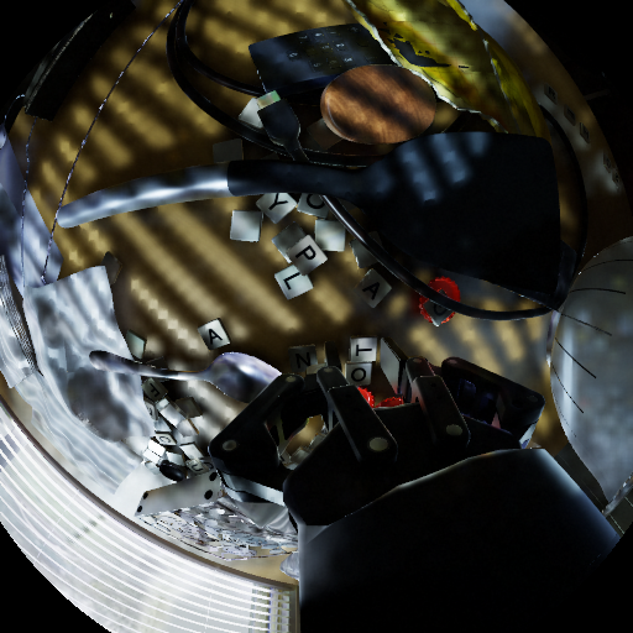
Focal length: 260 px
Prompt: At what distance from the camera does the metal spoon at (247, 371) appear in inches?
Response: About 6.9 inches from the camera.

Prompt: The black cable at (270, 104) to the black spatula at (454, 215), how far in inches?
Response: Straight line: 4.7 inches.

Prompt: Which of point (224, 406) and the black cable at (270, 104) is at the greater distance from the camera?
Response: Point (224, 406) is deeper.

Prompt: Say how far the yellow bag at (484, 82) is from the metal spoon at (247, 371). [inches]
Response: 10.7 inches or so.

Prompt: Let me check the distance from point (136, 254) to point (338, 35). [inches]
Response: It's about 7.8 inches.

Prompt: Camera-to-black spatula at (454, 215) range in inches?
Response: Estimated at 4.7 inches.

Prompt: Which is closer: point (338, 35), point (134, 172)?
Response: Point (338, 35) is closer to the camera.

